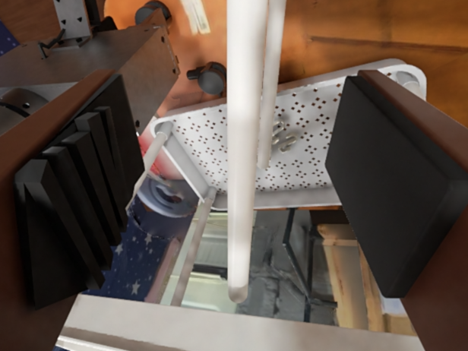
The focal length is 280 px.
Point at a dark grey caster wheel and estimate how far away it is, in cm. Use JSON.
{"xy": [217, 74], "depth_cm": 34.7}
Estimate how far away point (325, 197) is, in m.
0.47
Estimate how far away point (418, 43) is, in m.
0.30
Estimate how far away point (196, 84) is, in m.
0.40
